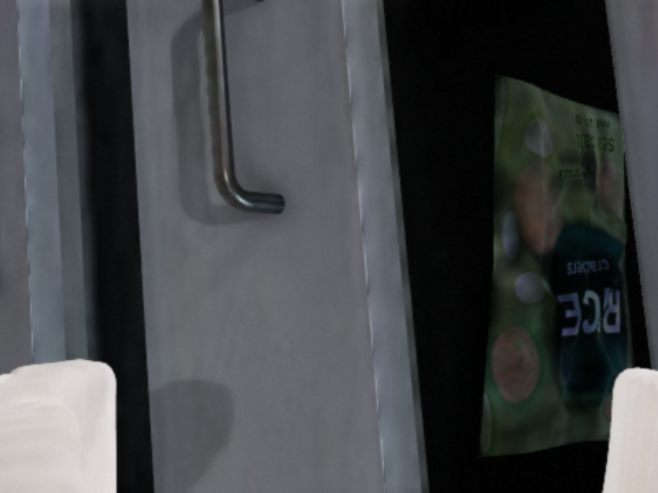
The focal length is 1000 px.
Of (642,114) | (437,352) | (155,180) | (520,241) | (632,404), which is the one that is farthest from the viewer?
(520,241)

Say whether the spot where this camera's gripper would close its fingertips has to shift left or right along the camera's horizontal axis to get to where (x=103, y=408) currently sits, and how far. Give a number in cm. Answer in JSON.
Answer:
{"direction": "left", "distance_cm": 3.3}

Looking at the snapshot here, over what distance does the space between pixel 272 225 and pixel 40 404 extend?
0.971 feet

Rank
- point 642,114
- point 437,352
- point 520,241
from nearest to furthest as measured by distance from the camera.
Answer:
point 642,114 → point 437,352 → point 520,241

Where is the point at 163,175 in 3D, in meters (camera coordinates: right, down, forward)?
(-0.072, -0.031, 0.440)

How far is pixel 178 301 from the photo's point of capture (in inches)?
16.88

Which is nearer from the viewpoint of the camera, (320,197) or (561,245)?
(320,197)

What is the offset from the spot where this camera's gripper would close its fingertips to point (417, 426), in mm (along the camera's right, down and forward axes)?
(29, 42, 229)

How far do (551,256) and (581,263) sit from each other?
0.116 ft

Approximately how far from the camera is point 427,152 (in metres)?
0.547

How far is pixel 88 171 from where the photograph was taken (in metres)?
0.666

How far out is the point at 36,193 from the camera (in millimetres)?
533

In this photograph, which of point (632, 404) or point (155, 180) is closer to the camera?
point (632, 404)

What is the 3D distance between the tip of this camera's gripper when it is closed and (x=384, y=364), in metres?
0.205

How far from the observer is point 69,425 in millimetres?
83

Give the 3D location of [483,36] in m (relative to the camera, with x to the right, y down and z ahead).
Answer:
(0.093, -0.128, 0.605)

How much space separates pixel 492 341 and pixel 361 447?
212 mm

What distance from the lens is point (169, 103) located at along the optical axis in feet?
1.442

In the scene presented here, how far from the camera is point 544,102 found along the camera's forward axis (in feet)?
1.977

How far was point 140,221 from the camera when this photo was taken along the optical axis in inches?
17.78

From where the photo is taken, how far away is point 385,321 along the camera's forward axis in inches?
13.94

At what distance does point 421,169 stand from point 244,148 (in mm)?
163

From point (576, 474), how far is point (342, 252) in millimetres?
313

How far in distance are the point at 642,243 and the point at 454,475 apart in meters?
0.296

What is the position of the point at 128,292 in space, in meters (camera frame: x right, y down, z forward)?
(-0.134, 0.031, 0.673)

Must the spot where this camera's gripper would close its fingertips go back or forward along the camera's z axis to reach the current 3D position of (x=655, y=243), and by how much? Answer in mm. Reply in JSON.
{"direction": "forward", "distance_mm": 102}
